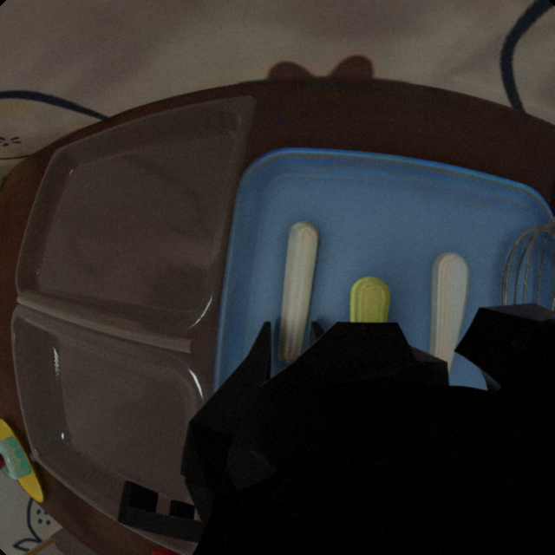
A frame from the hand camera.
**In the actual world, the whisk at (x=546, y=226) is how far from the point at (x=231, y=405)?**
~7.2 inches

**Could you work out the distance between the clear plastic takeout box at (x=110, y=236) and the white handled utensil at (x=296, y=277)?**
~5.7 inches

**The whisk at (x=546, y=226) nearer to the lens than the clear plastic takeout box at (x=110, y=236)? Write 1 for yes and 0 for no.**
1

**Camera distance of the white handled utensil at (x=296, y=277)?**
~5.8 inches

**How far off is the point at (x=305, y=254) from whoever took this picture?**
~5.8 inches

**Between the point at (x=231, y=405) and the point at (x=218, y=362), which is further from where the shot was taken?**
The point at (x=218, y=362)

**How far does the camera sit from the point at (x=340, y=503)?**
~0.7 inches

